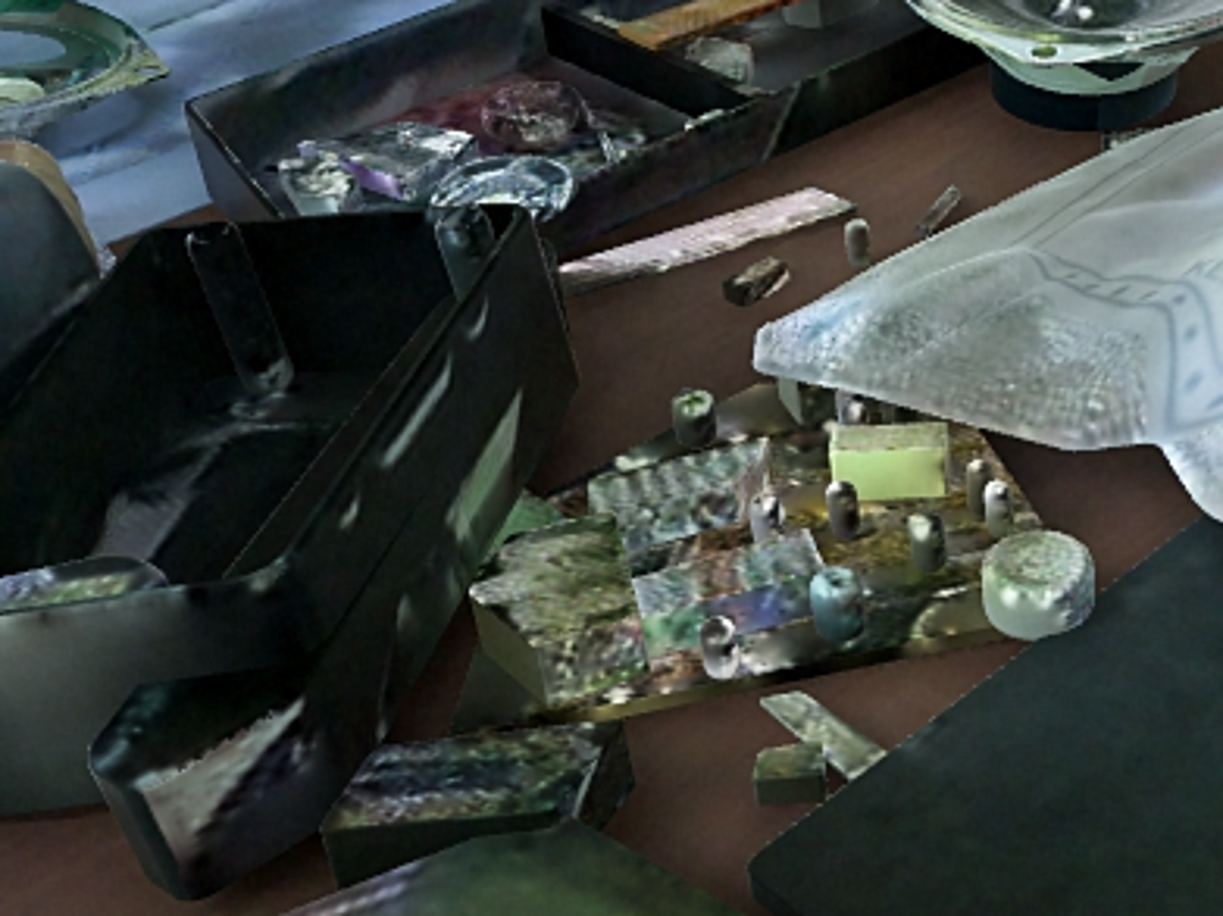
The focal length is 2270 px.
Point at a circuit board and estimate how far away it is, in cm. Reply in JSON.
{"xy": [911, 511], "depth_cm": 36.1}
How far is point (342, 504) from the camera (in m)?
0.31
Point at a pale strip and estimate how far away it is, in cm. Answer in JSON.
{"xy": [577, 282], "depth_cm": 42.9}
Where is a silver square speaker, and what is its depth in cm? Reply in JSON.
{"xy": [1105, 7], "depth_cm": 46.1}
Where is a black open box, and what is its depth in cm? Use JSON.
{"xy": [229, 623], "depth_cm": 30.1}
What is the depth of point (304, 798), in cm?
30.5
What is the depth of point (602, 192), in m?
0.44
